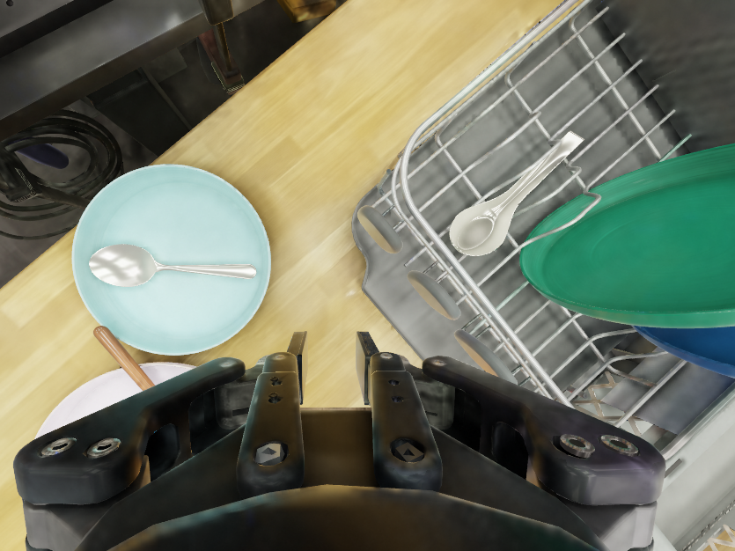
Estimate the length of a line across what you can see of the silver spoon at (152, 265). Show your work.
Physical span ~ 15.8 cm
Edge pixels: (89, 265), (253, 265)
Apparent span = 253 - 89 = 164 px
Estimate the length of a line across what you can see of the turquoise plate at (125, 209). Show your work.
Physical span ~ 18.7 cm
Edge pixels: (102, 190), (241, 329)
Apparent span = sqrt((241 - 102)**2 + (329 - 190)**2) = 197 px
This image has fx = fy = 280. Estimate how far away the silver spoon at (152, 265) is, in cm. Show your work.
Depth = focal length * physical span / apparent span = 280 * 15.8 / 164 = 27.0 cm
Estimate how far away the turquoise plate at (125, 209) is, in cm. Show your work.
Depth = focal length * physical span / apparent span = 280 * 18.7 / 197 = 26.6 cm
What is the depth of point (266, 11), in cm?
97.3
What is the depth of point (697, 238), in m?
0.198
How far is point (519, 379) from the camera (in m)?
0.310
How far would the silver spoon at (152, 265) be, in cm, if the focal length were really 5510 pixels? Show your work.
Depth = focal length * physical span / apparent span = 5510 * 15.8 / 164 = 530.8 cm
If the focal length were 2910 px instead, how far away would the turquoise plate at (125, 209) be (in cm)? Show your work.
Depth = focal length * physical span / apparent span = 2910 * 18.7 / 197 = 276.2 cm
